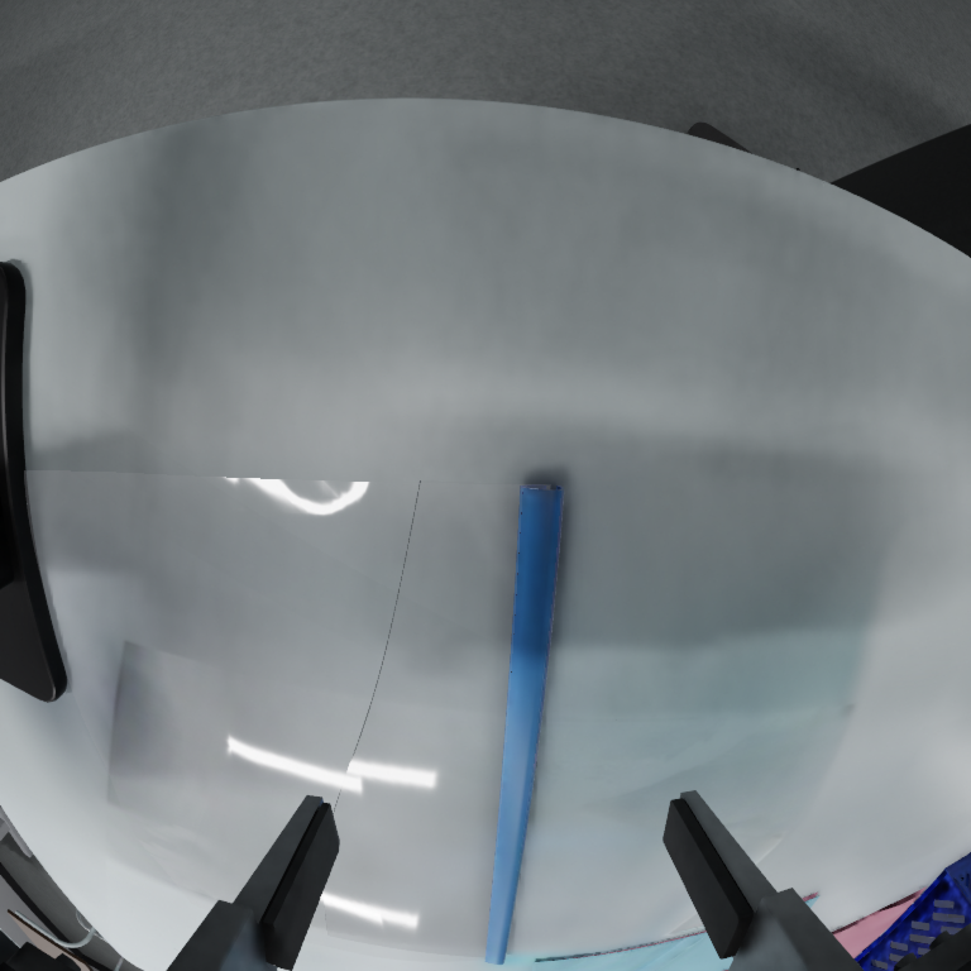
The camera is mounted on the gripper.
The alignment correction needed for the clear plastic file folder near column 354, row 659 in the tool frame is 4.7 cm left and 2.5 cm up.
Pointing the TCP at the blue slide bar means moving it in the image up.
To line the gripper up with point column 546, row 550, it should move 1.4 cm right and 6.2 cm up.
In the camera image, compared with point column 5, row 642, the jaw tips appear lower.
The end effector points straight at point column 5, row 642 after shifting 24.3 cm left and 0.3 cm up.
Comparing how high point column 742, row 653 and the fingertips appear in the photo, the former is higher.
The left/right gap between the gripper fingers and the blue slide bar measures 0.9 cm right.
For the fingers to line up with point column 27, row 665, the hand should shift 22.9 cm left.
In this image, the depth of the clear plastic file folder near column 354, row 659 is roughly 15.1 cm.
